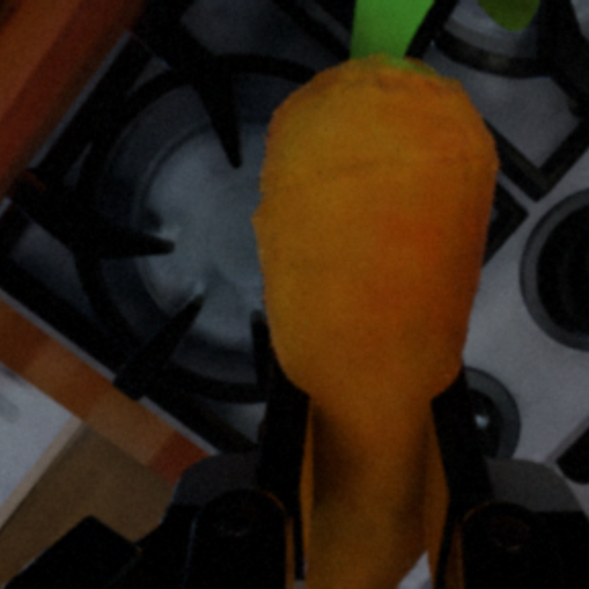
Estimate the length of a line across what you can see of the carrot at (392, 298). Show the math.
True size ≈ 3.5 cm
Opposite edges: (262, 273), (469, 314)
Size in pixels = √((469 - 262)² + (314 - 273)²) = 211 px
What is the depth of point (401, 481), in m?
0.103
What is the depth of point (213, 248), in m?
0.209
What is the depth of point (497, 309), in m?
0.225
